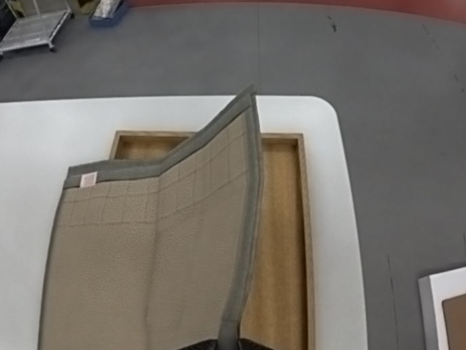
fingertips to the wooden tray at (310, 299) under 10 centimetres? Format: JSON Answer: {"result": false}
